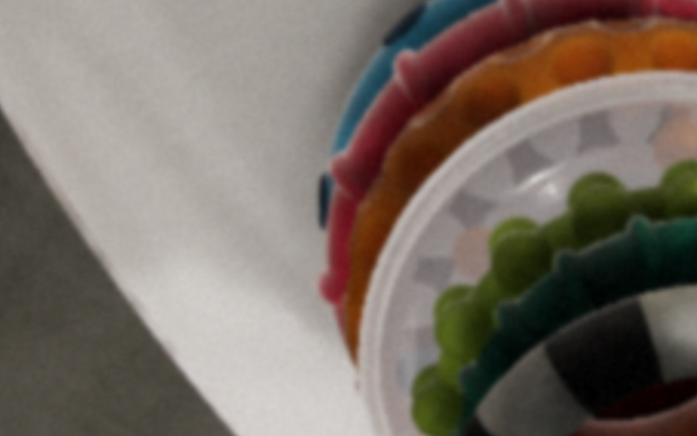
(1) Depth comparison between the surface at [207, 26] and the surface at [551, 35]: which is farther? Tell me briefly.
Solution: I'd go with the surface at [207, 26].
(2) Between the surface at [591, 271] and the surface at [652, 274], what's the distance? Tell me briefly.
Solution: About 0.7 cm, straight-line.
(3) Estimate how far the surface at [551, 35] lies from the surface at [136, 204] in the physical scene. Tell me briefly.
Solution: Roughly 11.3 cm.
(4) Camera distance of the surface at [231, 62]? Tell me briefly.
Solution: The depth is 29.3 cm.
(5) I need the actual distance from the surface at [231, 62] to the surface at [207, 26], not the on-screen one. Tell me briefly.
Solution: The distance is about 0.8 cm.
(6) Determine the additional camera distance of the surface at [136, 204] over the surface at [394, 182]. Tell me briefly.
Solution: I'd say 8.1 cm.
